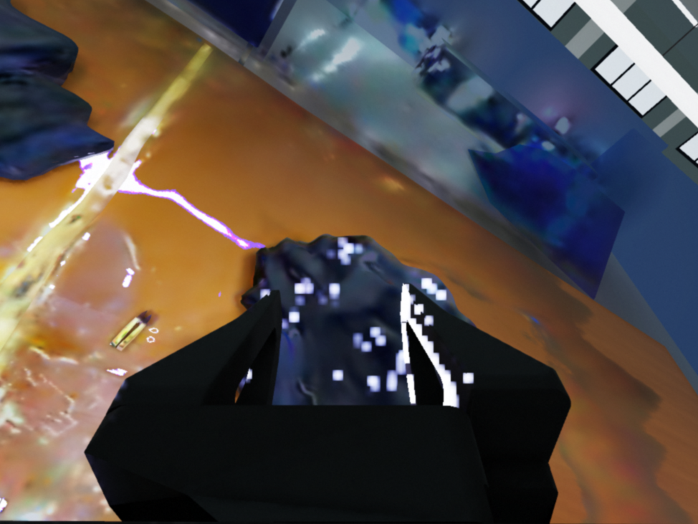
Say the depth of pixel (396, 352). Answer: Approximately 40.3 inches.
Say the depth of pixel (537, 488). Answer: Approximately 3.6 inches.
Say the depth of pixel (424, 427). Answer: Approximately 3.2 inches.
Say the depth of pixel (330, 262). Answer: Approximately 46.4 inches.
